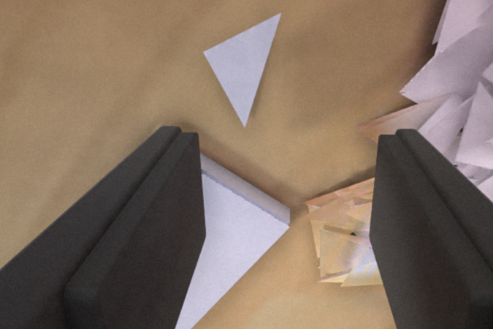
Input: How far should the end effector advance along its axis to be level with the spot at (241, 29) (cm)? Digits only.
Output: 2.7
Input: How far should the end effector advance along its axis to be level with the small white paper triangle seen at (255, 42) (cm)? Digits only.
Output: 2.7
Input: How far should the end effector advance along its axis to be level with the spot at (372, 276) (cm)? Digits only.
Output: 2.4
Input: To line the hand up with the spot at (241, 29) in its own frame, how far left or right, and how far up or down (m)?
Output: left by 0.011, then up by 0.026
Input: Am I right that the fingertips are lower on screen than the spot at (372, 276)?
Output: Nope.
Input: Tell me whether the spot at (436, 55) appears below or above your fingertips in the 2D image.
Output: Above.
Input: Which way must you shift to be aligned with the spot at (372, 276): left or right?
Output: right
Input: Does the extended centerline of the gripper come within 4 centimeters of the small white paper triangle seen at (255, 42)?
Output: Yep.
